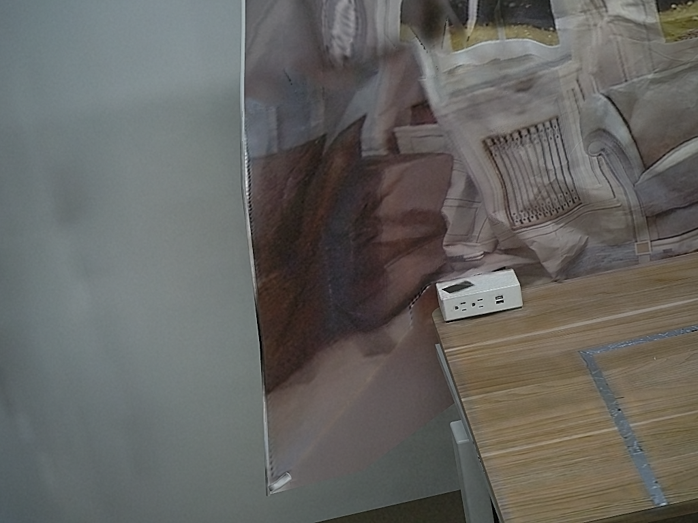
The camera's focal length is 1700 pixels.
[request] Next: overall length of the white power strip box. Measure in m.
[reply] 0.14
